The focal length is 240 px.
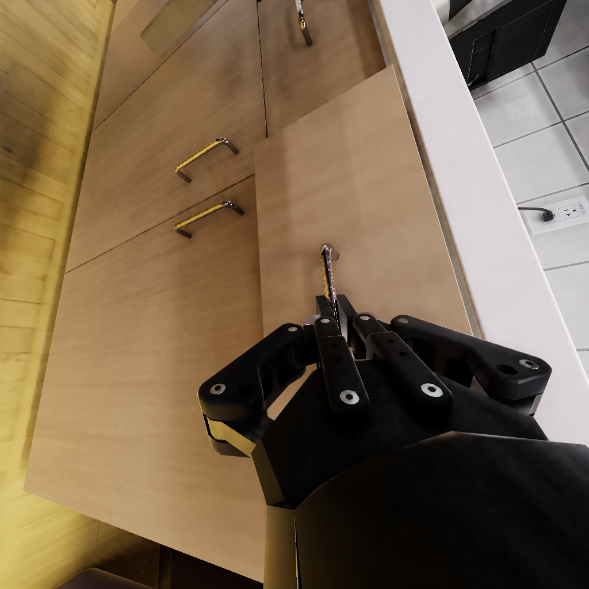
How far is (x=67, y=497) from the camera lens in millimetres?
368

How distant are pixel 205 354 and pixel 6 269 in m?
0.61

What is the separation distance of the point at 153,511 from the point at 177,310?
9.54 inches

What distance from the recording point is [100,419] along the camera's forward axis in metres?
0.37

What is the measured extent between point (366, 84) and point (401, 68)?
0.03 meters

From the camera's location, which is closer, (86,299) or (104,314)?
(104,314)

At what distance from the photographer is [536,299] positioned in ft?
0.45

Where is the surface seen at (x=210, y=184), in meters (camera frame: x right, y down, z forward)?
(-0.130, -0.169, 0.362)

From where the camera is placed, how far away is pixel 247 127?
347mm

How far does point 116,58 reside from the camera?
2.336ft

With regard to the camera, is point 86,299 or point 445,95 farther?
point 86,299

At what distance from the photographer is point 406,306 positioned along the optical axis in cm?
16.6

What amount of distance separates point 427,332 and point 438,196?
0.400ft

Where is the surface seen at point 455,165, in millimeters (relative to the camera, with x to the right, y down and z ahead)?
(118, -94, 172)

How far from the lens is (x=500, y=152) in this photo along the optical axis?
2.327 feet

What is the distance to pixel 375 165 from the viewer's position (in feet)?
0.65

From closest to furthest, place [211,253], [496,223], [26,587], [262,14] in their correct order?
[496,223] < [211,253] < [262,14] < [26,587]
